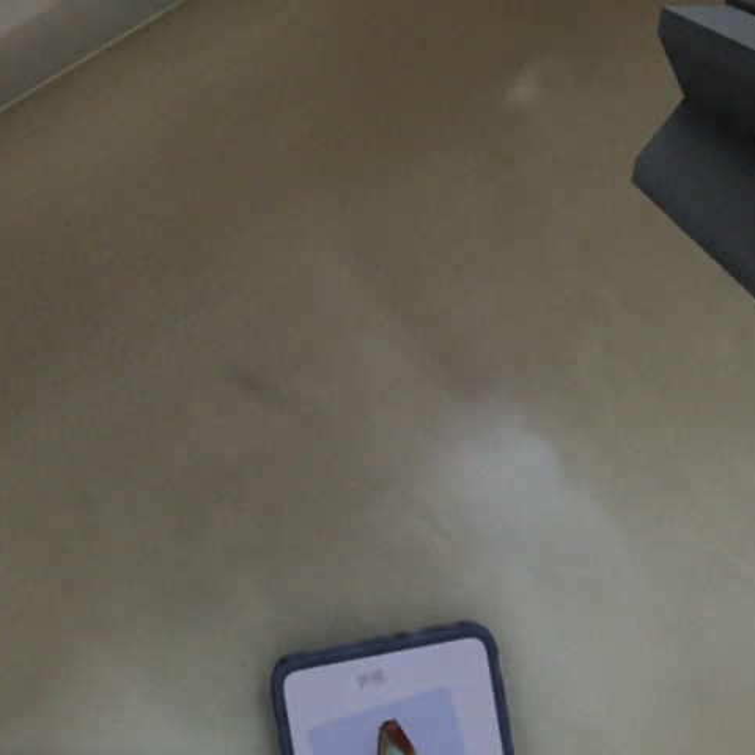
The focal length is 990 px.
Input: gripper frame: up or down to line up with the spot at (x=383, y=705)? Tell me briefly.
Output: Move the gripper down.
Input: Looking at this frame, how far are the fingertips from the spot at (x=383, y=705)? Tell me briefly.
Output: Around 0.260 m to the spot at (x=383, y=705).
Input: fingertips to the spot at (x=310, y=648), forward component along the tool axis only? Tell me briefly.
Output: Around 0.118 m forward.
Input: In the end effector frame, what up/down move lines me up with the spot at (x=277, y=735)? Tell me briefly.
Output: Roughly 0.242 m down.
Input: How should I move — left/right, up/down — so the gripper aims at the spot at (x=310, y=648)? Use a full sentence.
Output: The offset is 0.018 m to the right and 0.222 m down.
